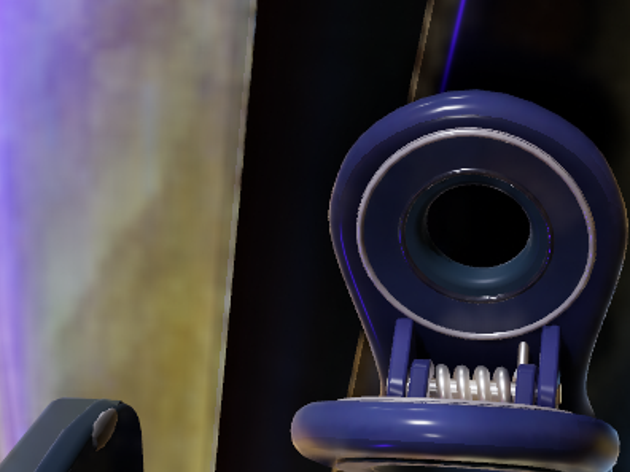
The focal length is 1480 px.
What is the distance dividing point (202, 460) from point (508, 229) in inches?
2.75

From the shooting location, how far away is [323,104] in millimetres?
170

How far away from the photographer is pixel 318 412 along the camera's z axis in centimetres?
14.1

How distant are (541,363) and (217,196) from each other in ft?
0.142

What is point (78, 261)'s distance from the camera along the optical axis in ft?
0.623

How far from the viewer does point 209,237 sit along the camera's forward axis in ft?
0.602

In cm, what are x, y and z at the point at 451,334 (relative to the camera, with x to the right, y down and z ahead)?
(1.6, 1.1, 17.0)

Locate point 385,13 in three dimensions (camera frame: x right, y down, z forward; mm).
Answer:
(8, -24, 159)

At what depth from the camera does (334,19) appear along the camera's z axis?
16.1 cm

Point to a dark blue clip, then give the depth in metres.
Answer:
[460, 442], 0.133 metres

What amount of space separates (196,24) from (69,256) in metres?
0.044

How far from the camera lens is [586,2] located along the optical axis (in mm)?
148

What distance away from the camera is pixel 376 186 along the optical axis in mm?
160

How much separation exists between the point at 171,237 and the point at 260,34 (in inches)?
1.28

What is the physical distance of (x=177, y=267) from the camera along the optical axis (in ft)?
0.618
